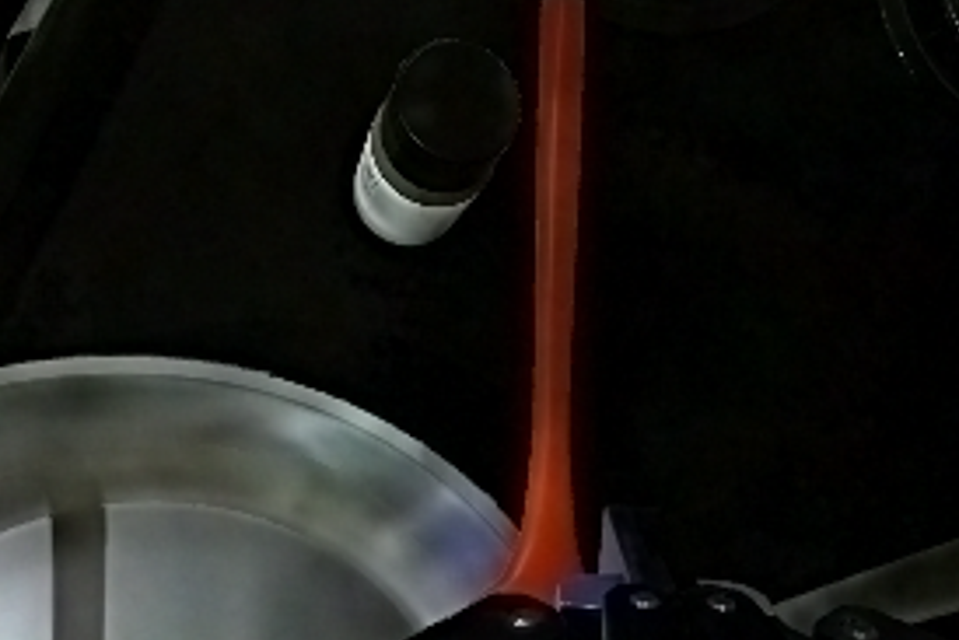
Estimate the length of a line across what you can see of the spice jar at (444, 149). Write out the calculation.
Physical size ≈ 4.3 cm
Endpoints: (375, 115), (493, 174)
Apparent size = √((493 − 375)² + (174 − 115)²) = 132 px
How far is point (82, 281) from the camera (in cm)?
30.0
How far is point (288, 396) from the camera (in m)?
0.256
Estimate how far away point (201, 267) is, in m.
0.312
